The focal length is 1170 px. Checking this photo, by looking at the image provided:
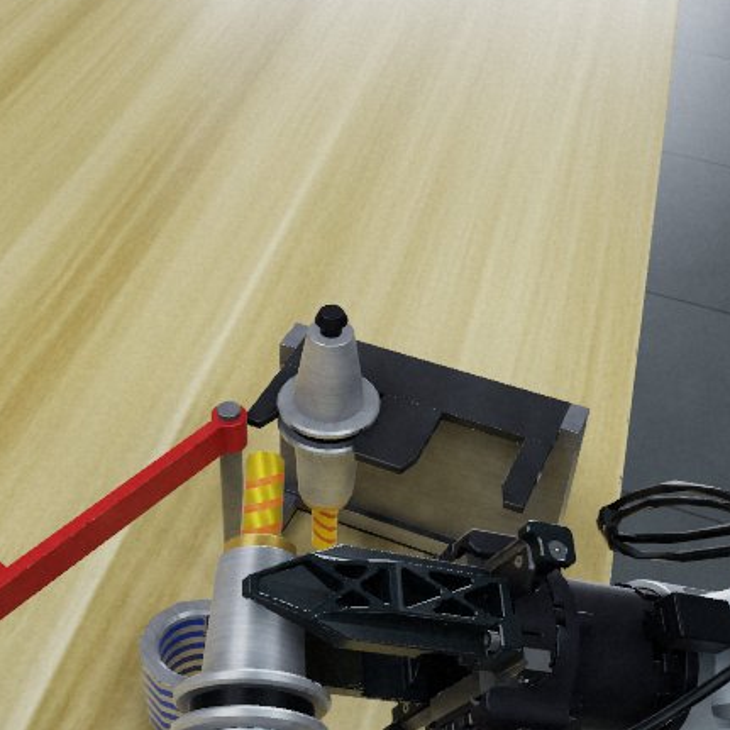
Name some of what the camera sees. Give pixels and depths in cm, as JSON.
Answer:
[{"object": "cutter", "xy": [259, 473], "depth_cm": 35.3}]

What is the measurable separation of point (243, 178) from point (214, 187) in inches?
0.91

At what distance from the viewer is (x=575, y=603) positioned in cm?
35.2

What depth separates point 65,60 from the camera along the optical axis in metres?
0.979

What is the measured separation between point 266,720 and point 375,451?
0.197 metres

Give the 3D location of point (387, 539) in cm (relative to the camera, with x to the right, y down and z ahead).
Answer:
(1.1, 8.7, 57.6)

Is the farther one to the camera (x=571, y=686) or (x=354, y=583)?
(x=571, y=686)

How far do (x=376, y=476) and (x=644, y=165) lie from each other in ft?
1.399

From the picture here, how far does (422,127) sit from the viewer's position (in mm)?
912

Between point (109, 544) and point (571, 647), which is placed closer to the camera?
point (571, 647)

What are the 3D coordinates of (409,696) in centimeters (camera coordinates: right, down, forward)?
(1.4, 10.6, 36.6)

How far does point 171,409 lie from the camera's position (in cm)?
64.7

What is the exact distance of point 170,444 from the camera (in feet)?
2.049

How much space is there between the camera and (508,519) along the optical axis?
54.0cm

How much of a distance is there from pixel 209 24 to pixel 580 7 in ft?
1.102

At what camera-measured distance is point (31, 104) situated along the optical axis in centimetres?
91.8

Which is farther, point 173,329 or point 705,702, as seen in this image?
point 173,329

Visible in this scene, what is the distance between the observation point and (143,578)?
1.806 feet
